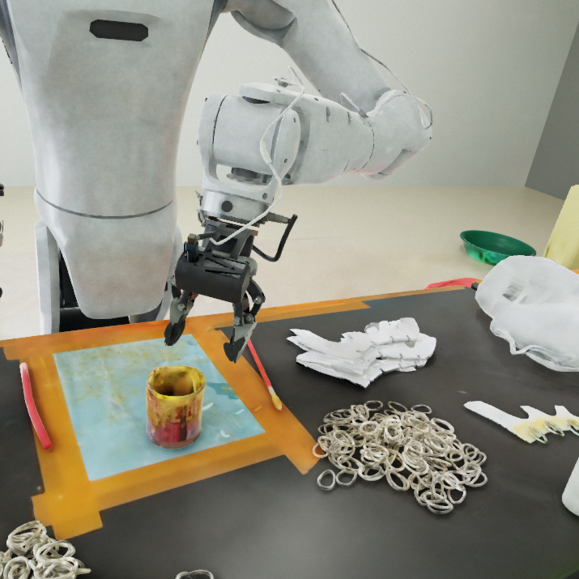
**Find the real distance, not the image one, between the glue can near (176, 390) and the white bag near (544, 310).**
about 25.2 inches

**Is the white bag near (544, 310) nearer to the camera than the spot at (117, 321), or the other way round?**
the white bag near (544, 310)

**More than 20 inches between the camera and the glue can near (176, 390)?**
yes

